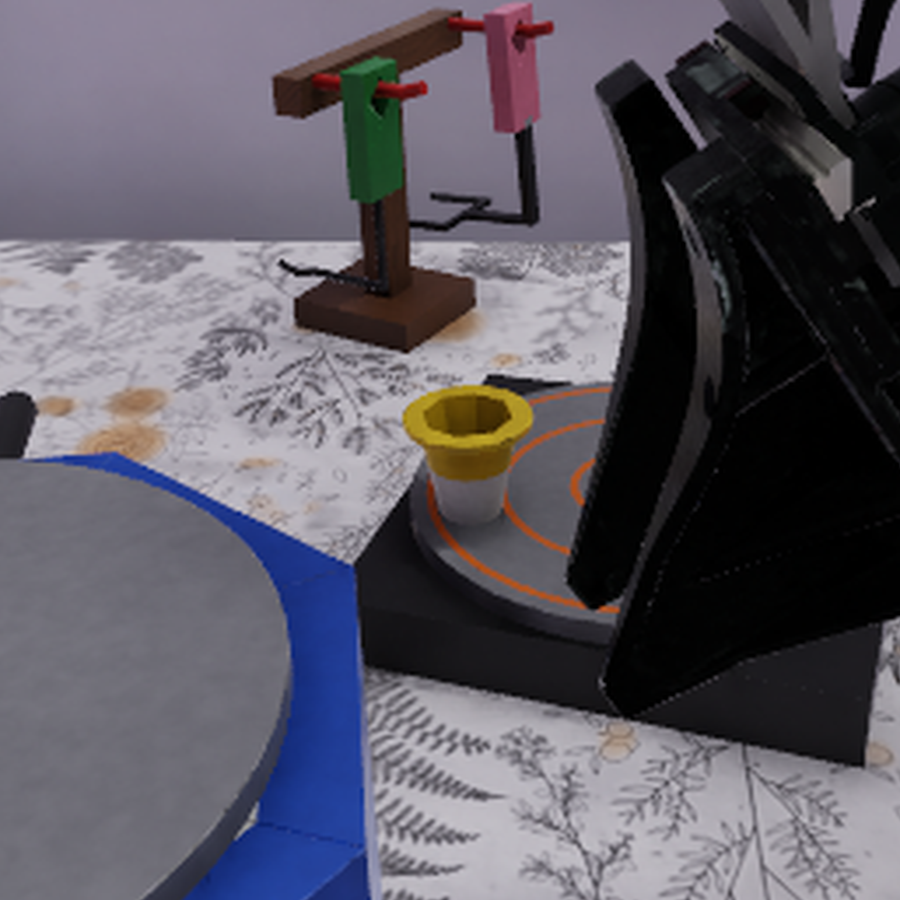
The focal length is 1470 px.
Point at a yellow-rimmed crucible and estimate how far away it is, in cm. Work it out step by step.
Pixel: (460, 478)
Opposite edges: (467, 385), (467, 524)
Apparent size = 524 - 385 = 139 px
Actual size ≈ 4.9 cm
Depth = focal length · actual size / apparent size = 1470 · 4.9 / 139 = 51.8 cm
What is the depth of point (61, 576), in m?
0.282
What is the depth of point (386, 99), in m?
0.640
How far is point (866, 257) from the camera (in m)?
0.287
